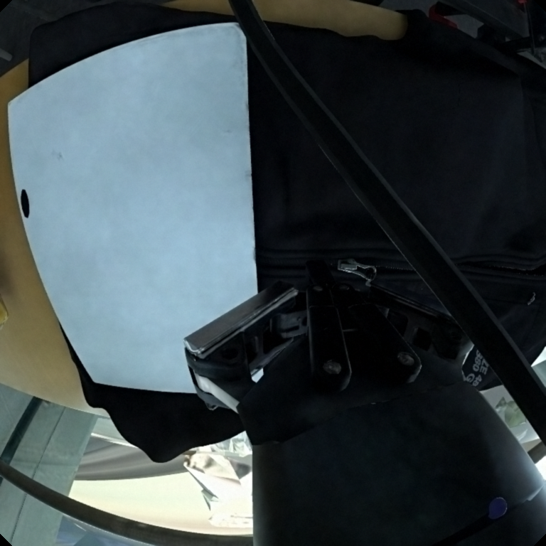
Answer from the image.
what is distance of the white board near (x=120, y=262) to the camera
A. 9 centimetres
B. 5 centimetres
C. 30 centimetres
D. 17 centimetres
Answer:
D
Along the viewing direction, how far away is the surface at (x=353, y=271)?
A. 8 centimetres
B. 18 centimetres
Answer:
B
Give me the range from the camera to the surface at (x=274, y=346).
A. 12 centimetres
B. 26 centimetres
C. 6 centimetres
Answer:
A
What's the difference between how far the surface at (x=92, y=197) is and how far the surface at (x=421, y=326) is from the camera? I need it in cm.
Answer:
4 centimetres
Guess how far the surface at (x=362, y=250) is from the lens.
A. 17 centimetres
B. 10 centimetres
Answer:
A
